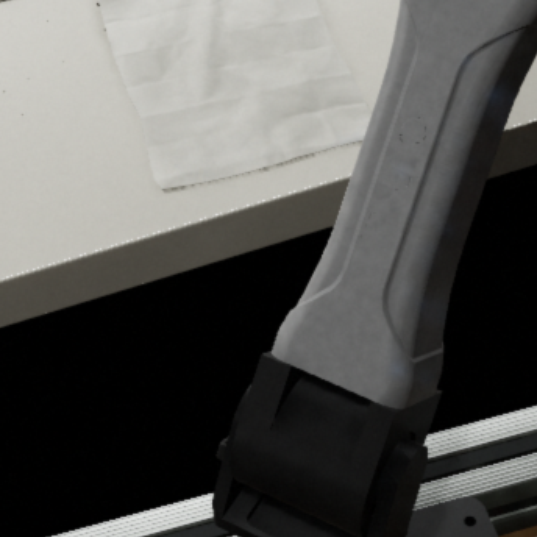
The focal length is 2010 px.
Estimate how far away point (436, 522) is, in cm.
99.6
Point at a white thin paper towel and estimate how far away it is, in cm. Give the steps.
Position in the image: (202, 41)
Edge pixels: (124, 88), (327, 30)
Apparent size = sqrt((327 - 124)^2 + (88 - 30)^2) = 211 px
Physical size ≈ 12.2 cm
Depth = focal length * physical size / apparent size = 2010 * 12.2 / 211 = 116.2 cm
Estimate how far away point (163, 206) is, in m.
1.067
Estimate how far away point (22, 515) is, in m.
1.274
